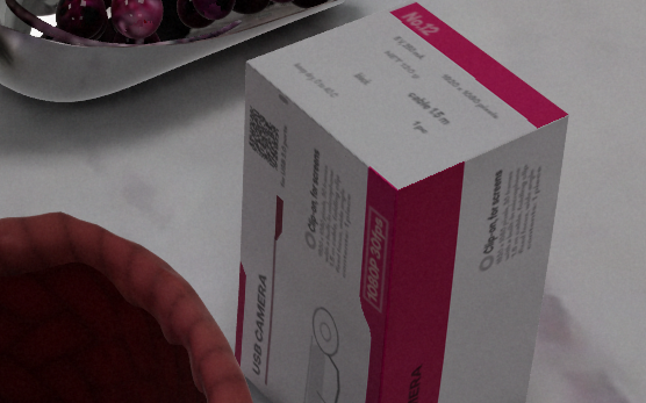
camera range to the point at [551, 318] (mm) ... 724
the white box seen at [435, 218]-to-point at [594, 18] depth gap (mm) ... 287
deeper object, the point at [342, 93] vs the point at [591, 157] ... point at [591, 157]
